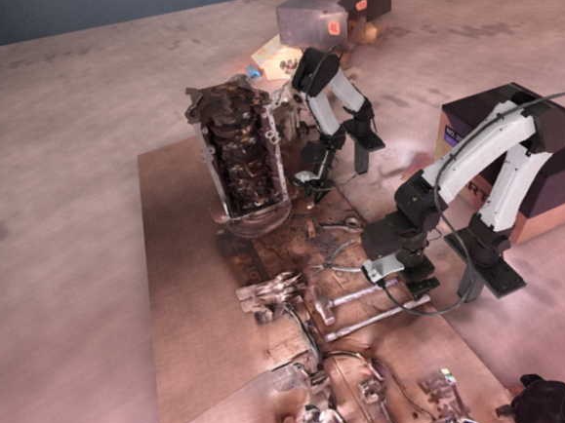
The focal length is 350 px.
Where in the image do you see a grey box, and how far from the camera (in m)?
(309, 21), 2.333 m

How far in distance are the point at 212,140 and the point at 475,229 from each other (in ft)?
2.542

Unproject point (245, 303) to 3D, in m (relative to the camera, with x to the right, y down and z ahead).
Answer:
(-0.106, 0.268, 1.026)

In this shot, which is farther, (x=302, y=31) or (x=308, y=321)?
(x=302, y=31)

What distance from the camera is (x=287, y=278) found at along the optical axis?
107.2cm

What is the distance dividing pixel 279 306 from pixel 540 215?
0.822m

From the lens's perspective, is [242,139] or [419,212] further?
[242,139]

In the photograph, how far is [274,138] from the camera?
1087 millimetres

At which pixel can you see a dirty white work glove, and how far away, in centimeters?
(274, 308), 99.9 centimeters

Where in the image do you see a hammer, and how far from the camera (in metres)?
(322,300), 0.970 metres

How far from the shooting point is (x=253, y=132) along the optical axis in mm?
1075

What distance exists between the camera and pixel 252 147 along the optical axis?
1082mm

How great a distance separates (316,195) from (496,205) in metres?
0.651

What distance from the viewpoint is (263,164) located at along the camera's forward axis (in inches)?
45.39

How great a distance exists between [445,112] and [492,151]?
2.286 ft

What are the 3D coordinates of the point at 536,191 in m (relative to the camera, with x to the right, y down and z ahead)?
(0.699, -0.057, 0.909)

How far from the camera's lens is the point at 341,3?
7.567ft

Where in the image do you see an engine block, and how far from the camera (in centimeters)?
(238,134), 103.3 centimeters

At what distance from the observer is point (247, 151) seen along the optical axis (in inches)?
42.14

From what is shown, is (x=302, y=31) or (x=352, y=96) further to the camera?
(x=302, y=31)

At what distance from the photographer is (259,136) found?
1121 mm
